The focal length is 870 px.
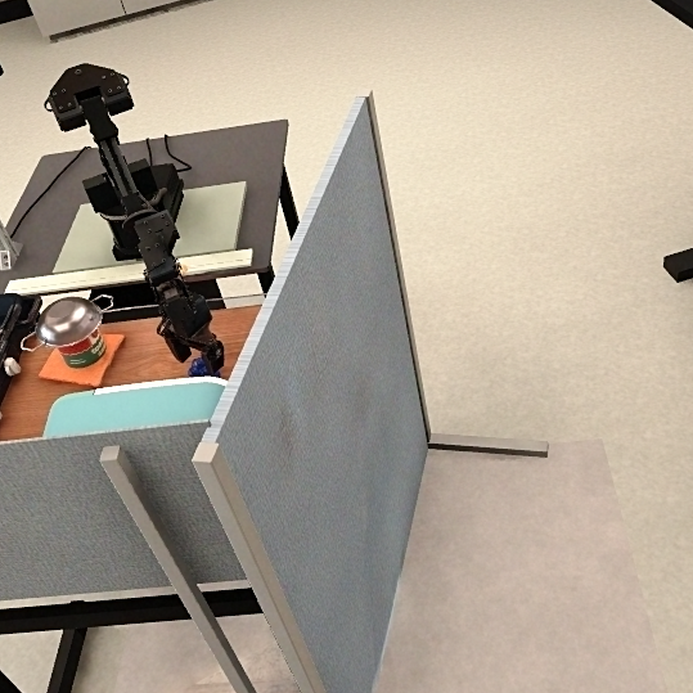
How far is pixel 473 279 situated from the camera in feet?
7.626

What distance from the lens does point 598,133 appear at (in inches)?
107.25

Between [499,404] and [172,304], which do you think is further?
[499,404]

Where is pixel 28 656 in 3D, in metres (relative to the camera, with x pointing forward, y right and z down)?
(1.747, -0.632, 0.615)

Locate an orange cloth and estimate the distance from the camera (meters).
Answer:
(50, 368), 1.296 meters

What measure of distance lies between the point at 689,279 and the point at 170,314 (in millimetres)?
1538

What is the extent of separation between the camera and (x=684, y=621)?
1557mm

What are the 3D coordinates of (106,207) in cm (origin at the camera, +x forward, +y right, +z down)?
(140.2, -38.9, -22.5)

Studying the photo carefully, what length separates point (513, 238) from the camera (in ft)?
7.940

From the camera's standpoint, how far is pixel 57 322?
4.034ft

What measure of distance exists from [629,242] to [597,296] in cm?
23.5

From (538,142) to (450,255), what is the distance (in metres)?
0.610

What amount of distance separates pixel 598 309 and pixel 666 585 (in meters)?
0.769

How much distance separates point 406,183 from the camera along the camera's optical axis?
2.711 m

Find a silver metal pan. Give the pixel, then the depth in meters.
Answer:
(82, 316), 1.238 meters

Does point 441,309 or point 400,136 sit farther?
point 400,136

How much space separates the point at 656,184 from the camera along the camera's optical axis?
2.482 meters

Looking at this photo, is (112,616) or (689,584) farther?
(689,584)

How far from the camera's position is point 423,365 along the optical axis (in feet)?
6.979
